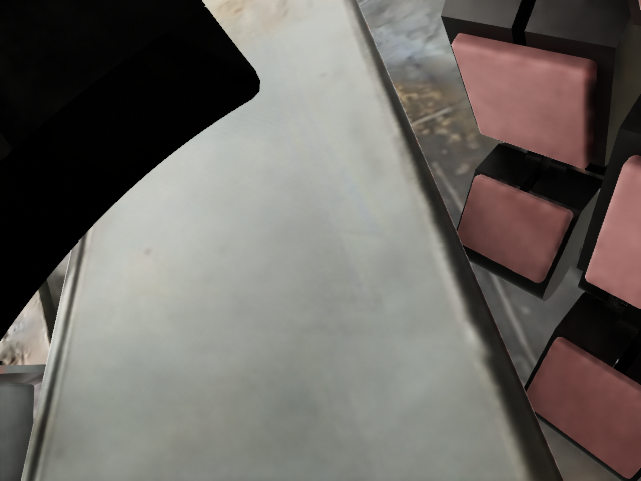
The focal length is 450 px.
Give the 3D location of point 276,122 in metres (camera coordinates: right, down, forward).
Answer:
(-0.012, -0.033, 0.125)

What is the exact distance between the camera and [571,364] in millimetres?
90

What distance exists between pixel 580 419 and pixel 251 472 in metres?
0.07

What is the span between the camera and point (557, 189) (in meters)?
0.10

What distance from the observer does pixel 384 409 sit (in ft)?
0.24

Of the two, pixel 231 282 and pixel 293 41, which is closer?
pixel 231 282

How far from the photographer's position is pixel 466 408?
71mm

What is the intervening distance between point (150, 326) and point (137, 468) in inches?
1.15

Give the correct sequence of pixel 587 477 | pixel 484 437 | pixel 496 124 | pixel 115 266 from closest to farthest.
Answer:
pixel 484 437 → pixel 496 124 → pixel 115 266 → pixel 587 477

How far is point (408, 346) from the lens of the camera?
0.259ft

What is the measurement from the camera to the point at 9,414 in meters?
0.11

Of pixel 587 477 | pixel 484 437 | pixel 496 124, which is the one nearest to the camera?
pixel 484 437

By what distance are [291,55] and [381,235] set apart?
7.7 centimetres

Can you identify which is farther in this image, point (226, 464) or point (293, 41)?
point (293, 41)

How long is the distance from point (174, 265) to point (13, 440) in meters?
0.06

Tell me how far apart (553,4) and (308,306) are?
0.06 metres

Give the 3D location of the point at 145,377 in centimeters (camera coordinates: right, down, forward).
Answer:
(-3.7, 2.9, 9.4)

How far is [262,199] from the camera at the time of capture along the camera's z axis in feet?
0.36

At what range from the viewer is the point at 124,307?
10.6 centimetres

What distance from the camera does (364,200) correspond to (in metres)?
0.10

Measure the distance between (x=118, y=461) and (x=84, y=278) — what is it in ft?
0.17

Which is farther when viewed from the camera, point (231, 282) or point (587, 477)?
point (587, 477)

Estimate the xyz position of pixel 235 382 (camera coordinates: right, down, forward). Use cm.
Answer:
(-1.6, 2.7, 8.6)
